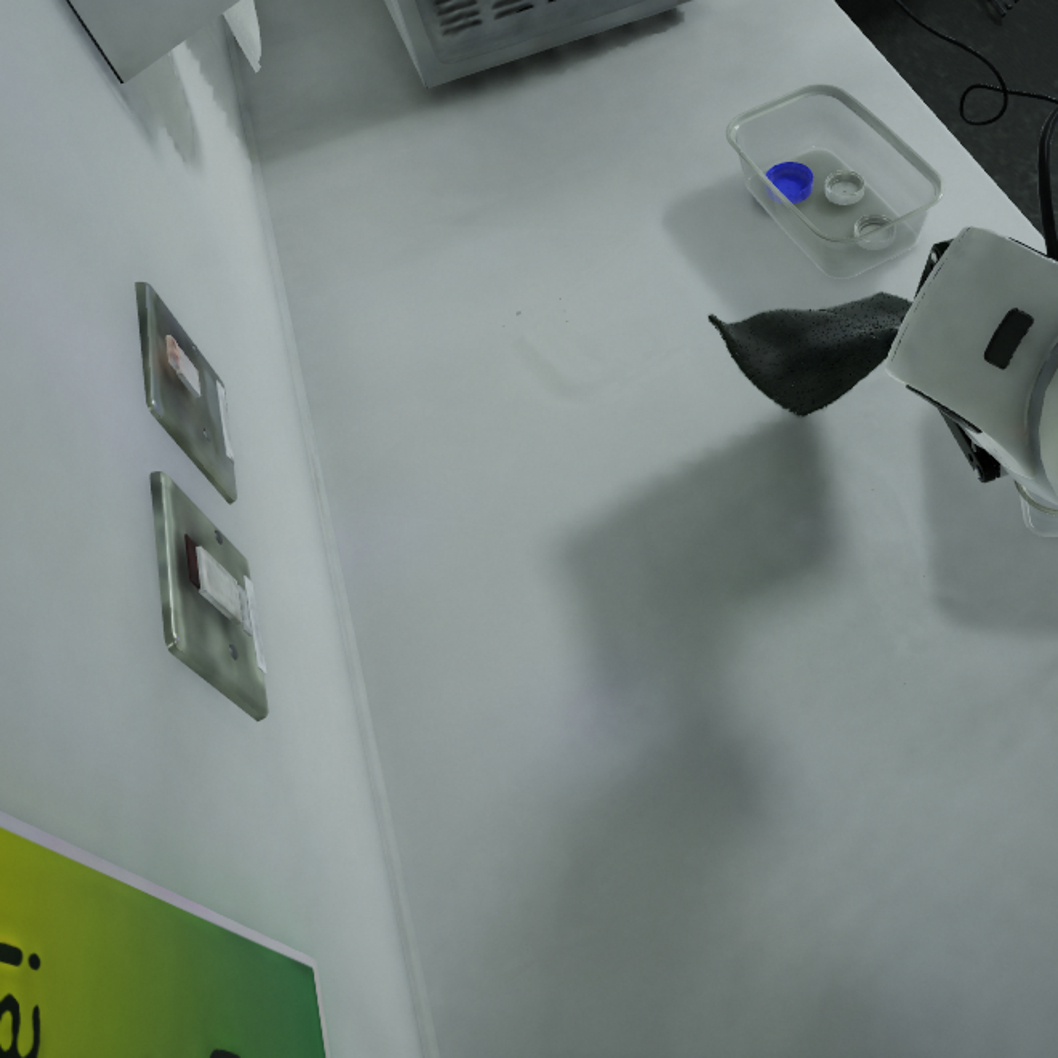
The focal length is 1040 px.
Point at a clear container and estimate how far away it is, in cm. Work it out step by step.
Location: (892, 180)
Edge pixels: (780, 225), (883, 123)
Span in pixels = sqrt((883 - 780)^2 + (225 - 123)^2) = 145 px
Real span ≈ 11.4 cm
Distance = focal length * real span / span in pixels = 1040 * 11.4 / 145 = 81.8 cm
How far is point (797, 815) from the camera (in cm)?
57.0
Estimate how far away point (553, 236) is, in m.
0.862
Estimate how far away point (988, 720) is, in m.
0.590
